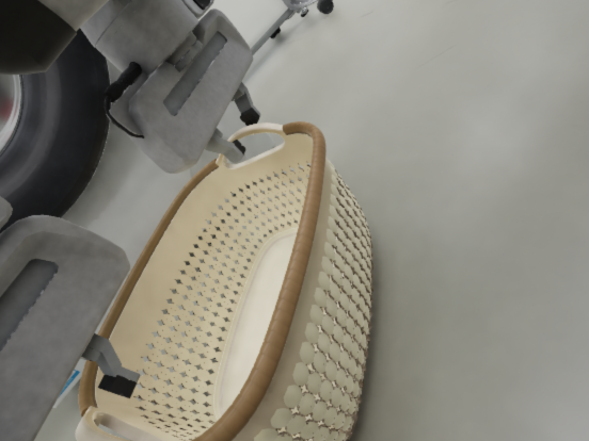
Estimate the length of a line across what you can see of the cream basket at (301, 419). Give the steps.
Physical size ≈ 25.5 cm
Opposite edges: (122, 286), (371, 306)
Apparent size = √((371 − 122)² + (306 − 286)²) = 250 px
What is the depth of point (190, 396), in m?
0.340
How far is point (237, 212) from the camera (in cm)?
45.1
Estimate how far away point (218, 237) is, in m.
0.438
